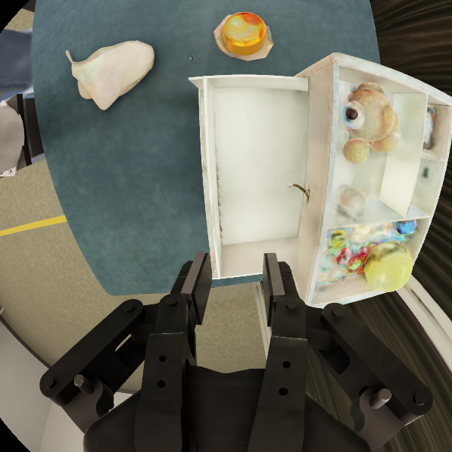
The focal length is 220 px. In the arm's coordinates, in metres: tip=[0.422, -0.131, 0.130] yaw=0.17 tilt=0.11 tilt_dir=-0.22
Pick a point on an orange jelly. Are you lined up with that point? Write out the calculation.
Orange jelly: pixel (241, 41)
Where the gripper would land: (230, 191)
Offset right in the picture ≈ 0.019 m
Offset up in the picture ≈ 0.207 m
Picture right, in the arm's axes = (cos(yaw), sin(yaw)) = (cos(0.17), sin(0.17)) = (0.986, 0.169)
Picture up, in the arm's axes = (-sin(yaw), cos(yaw)) = (-0.169, 0.986)
Move = offset right × picture right + offset up × picture up = 0.019 × (0.986, 0.169) + 0.207 × (-0.169, 0.986) = (-0.016, 0.207) m
Goal = tip + move = (0.422, -0.131) + (-0.016, 0.207) = (0.406, 0.076) m
Length of the move = √((-0.016)² + 0.207²) = 0.208 m
Lined up (within 0.02 m)? 0.208 ≥ 0.02, so no
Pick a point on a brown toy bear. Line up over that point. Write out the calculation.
Brown toy bear: pixel (384, 132)
Where the gripper would land: (230, 191)
Offset right in the picture ≈ 0.105 m
Offset up in the picture ≈ 0.080 m
Picture right, in the arm's axes = (cos(yaw), sin(yaw)) = (cos(0.17), sin(0.17)) = (0.986, 0.169)
Picture up, in the arm's axes = (-sin(yaw), cos(yaw)) = (-0.169, 0.986)
Move = offset right × picture right + offset up × picture up = 0.105 × (0.986, 0.169) + 0.080 × (-0.169, 0.986) = (0.090, 0.097) m
Goal = tip + move = (0.422, -0.131) + (0.090, 0.097) = (0.512, -0.034) m
Length of the move = √(0.090² + 0.097²) = 0.132 m
Already lined up (within 0.02 m)? 0.132 ≥ 0.02, so no
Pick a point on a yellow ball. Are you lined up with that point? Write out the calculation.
Yellow ball: pixel (391, 260)
Where the gripper would land: (230, 191)
Offset right in the picture ≈ 0.132 m
Offset up in the picture ≈ -0.020 m
Picture right, in the arm's axes = (cos(yaw), sin(yaw)) = (cos(0.17), sin(0.17)) = (0.986, 0.169)
Picture up, in the arm's axes = (-sin(yaw), cos(yaw)) = (-0.169, 0.986)
Move = offset right × picture right + offset up × picture up = 0.132 × (0.986, 0.169) + (-0.020) × (-0.169, 0.986) = (0.134, 0.003) m
Goal = tip + move = (0.422, -0.131) + (0.134, 0.003) = (0.556, -0.128) m
Length of the move = √(0.134² + 0.003²) = 0.134 m
Lined up (within 0.02 m)? 0.134 ≥ 0.02, so no
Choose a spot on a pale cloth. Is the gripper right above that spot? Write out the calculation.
Pale cloth: pixel (125, 64)
Where the gripper would land: (230, 191)
Offset right in the picture ≈ -0.163 m
Offset up in the picture ≈ 0.191 m
Picture right, in the arm's axes = (cos(yaw), sin(yaw)) = (cos(0.17), sin(0.17)) = (0.986, 0.169)
Picture up, in the arm's axes = (-sin(yaw), cos(yaw)) = (-0.169, 0.986)
Move = offset right × picture right + offset up × picture up = -0.163 × (0.986, 0.169) + 0.191 × (-0.169, 0.986) = (-0.193, 0.161) m
Goal = tip + move = (0.422, -0.131) + (-0.193, 0.161) = (0.229, 0.030) m
Length of the move = √((-0.193)² + 0.161²) = 0.251 m
Lined up (within 0.02 m)? 0.251 ≥ 0.02, so no
